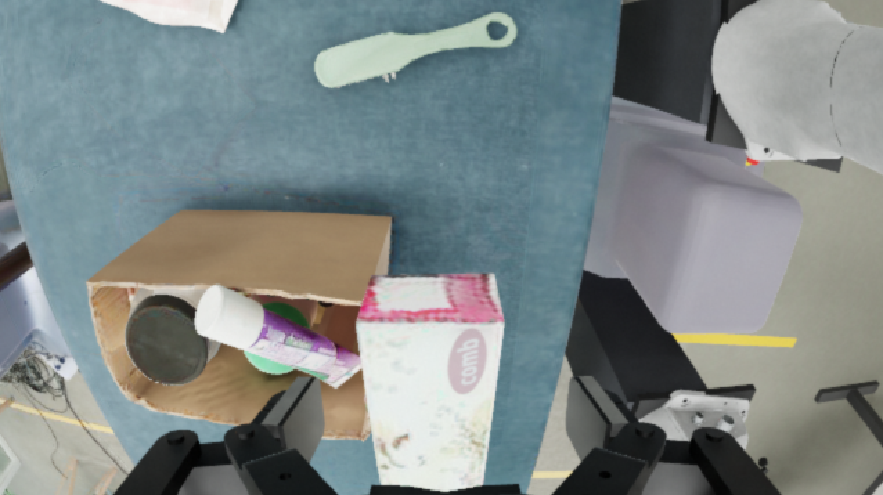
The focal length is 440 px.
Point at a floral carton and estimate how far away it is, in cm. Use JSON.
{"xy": [415, 386], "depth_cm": 19.0}
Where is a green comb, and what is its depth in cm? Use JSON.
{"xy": [354, 60], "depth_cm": 30.2}
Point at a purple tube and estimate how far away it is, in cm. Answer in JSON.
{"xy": [337, 368], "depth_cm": 34.2}
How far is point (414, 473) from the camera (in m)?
0.23
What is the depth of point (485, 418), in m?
0.20
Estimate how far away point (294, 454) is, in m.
0.08
